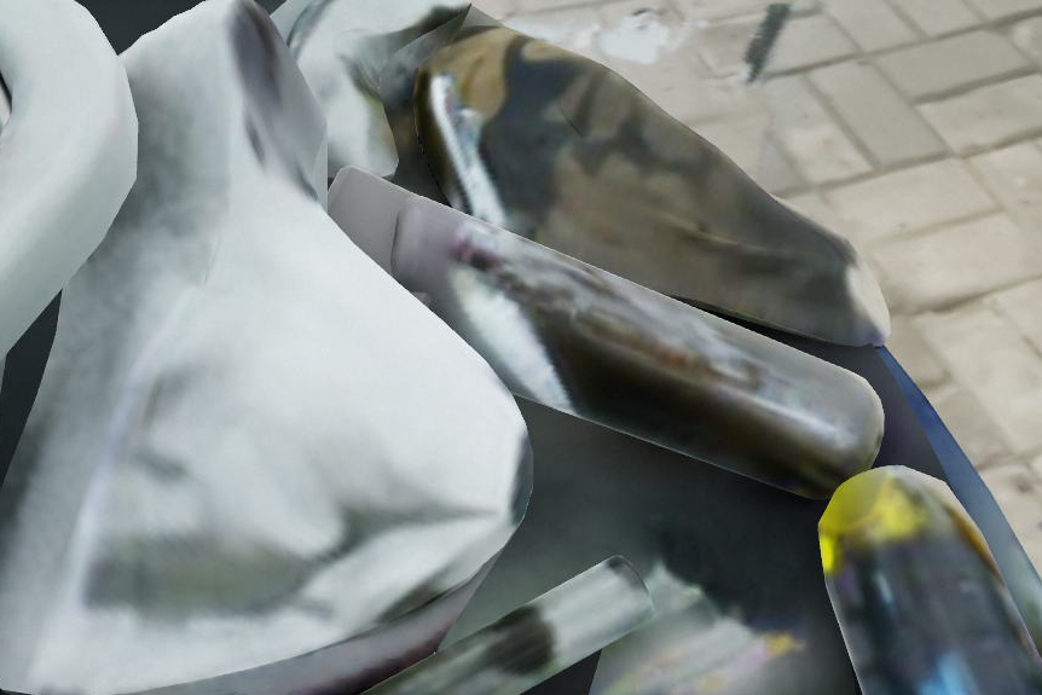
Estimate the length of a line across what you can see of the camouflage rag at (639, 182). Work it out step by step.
Real span ≈ 11.8 cm
Endpoints: (414, 90), (874, 278)
Span in the image = √((874 − 414)² + (278 − 90)²) = 497 px
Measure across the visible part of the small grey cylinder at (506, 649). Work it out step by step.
Real span ≈ 1.1 cm
Endpoints: (491, 622), (528, 689)
Span in the image = √((528 − 491)² + (689 − 622)²) = 77 px
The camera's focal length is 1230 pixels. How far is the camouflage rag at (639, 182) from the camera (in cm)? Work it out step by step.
Distance = focal length × real span ÷ span in the image = 1230 × 11.8 ÷ 497 = 29.2 cm
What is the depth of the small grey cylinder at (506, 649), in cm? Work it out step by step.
Distance = focal length × real span ÷ span in the image = 1230 × 1.1 ÷ 77 = 17.6 cm
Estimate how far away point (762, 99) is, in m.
1.591
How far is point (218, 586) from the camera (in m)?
0.172
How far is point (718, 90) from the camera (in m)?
1.598
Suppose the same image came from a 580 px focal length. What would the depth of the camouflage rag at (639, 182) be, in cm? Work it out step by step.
Distance = focal length × real span ÷ span in the image = 580 × 11.8 ÷ 497 = 13.8 cm
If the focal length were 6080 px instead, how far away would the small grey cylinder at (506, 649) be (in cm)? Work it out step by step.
Distance = focal length × real span ÷ span in the image = 6080 × 1.1 ÷ 77 = 86.9 cm
